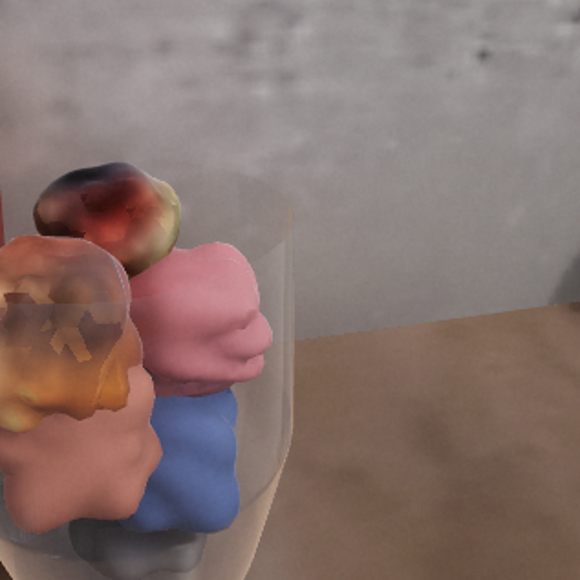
Q: What's the z-distance of the point at (551, 313) from the camera? Use mm.
A: 321
Q: Not the pixel distance, the real one: how far is the point at (85, 284) from the point at (401, 333)? Use mm.
A: 206
Q: The point at (85, 284) — depth? Use mm.
A: 116
